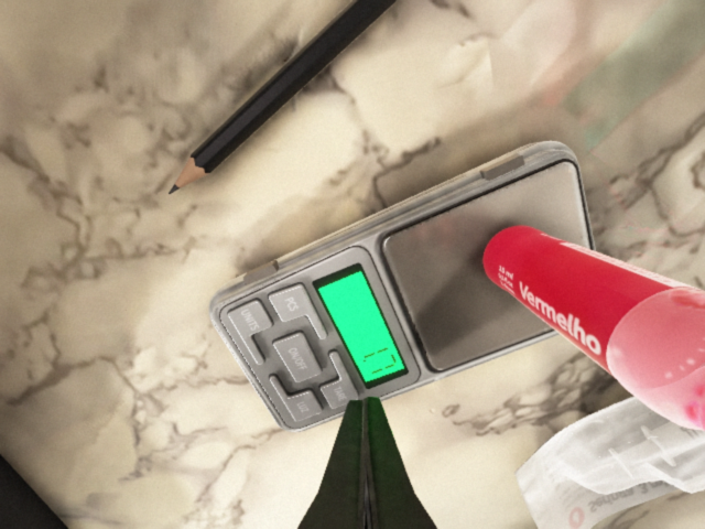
Give me the range from the camera to pixel <301, 304>. Answer in cm. A rough figure will do. Answer in a sentence. It's about 9cm away.
The black pencil at <213, 148> is how far from the camera, in cm? A rough figure will do. Tell me briefly. Around 9cm.
How far into the scene is the silver digital scale at <388, 334>, counting from the camera, in cm? A rough figure will do. Answer in a sentence. It's about 10cm away.
So is pixel <305, 301> further from the camera than 20cm, would you say? nope
Can you tell if pixel <546, 319> is closer to the camera than pixel <496, 354>? yep
So is pixel <286, 301> further from the camera than 13cm, would you say? nope
